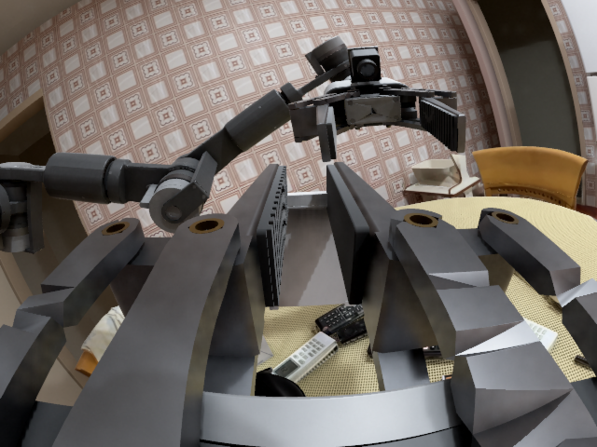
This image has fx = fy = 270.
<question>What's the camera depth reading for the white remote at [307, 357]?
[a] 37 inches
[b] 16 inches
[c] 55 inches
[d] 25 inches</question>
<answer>[b]</answer>
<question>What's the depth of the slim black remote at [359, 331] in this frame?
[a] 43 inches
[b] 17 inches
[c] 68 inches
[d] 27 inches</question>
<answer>[b]</answer>
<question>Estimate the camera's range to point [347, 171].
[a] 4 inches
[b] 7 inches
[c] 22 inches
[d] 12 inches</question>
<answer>[a]</answer>
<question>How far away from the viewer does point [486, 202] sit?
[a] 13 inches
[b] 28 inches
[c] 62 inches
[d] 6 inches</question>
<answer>[b]</answer>
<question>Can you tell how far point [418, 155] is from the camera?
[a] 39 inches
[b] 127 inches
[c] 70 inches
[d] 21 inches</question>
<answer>[c]</answer>
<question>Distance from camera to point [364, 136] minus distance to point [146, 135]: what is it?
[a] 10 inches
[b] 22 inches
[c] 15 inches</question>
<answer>[c]</answer>
